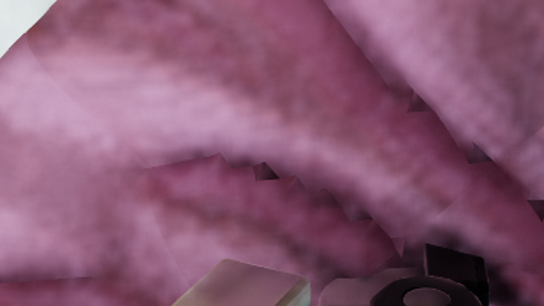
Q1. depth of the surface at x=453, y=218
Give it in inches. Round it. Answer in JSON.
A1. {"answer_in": 5}

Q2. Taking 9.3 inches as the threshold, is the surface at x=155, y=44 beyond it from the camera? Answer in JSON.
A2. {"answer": false}

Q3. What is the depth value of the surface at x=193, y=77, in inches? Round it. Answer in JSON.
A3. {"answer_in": 6}

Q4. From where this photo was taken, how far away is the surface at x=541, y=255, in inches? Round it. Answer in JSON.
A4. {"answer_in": 5}

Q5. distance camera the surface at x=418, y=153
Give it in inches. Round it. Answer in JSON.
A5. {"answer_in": 5}

